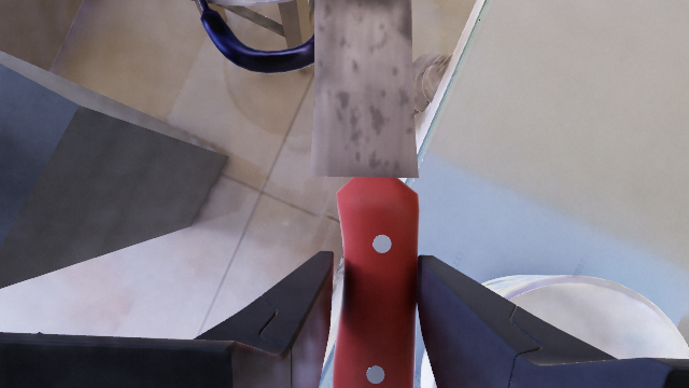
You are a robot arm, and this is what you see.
Pixel <62, 28> nearer to the lens than pixel <79, 240>? Reply YES or NO.
NO.
Tell me by how much pixel <360, 215> is farther from the camera than pixel <506, 302>.
25 mm.
closer to camera: pixel <340, 151> or pixel <253, 63>?
Pixel <340, 151>.
